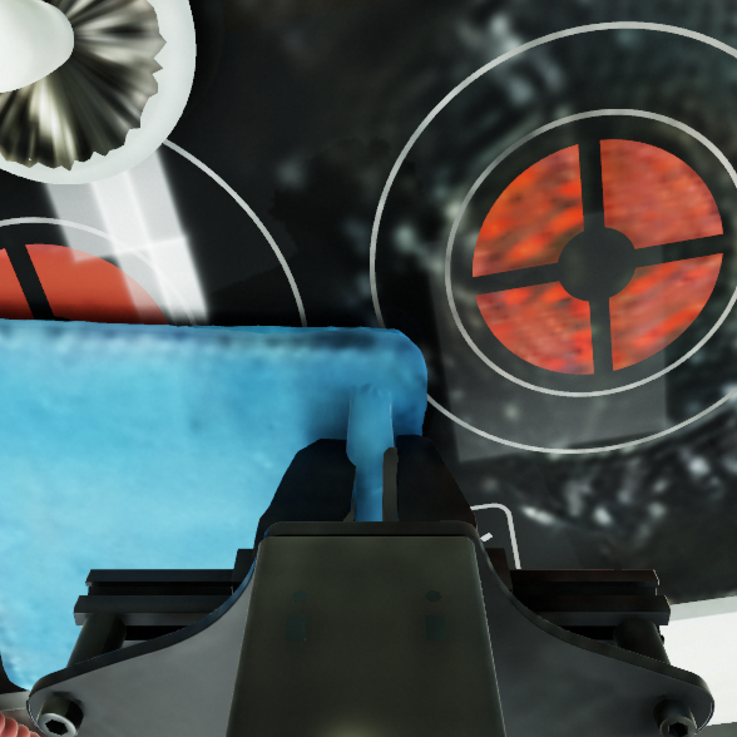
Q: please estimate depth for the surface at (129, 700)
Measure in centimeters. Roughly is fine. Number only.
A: 12
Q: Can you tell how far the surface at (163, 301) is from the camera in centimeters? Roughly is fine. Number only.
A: 17
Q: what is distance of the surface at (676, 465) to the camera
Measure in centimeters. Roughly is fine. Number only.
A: 19
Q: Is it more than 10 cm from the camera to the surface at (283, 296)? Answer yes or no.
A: yes
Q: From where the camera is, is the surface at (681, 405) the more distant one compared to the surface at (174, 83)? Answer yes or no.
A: yes
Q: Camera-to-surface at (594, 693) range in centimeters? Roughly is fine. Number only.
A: 12
